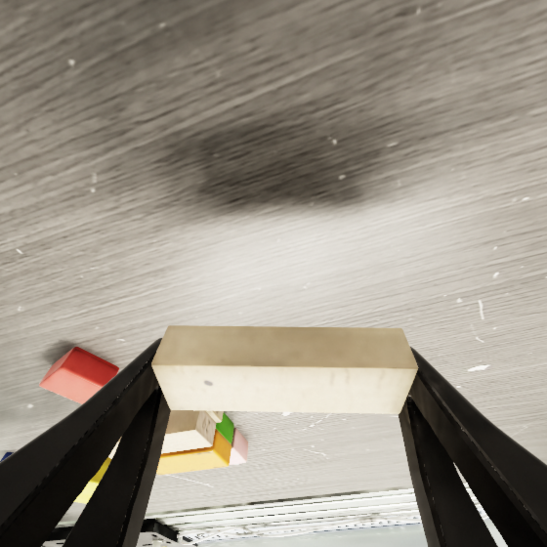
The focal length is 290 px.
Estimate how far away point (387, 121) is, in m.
0.106
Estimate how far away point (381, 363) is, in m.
0.082
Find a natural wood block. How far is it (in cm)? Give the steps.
Pixel: (210, 368)
Endpoints: (152, 366), (416, 371)
Apparent size = sqrt((416 - 152)^2 + (371 - 366)^2) = 264 px
Real size ≈ 7.4 cm
Distance = focal length * real size / apparent size = 290 * 7.4 / 264 = 8.1 cm
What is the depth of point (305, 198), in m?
0.123
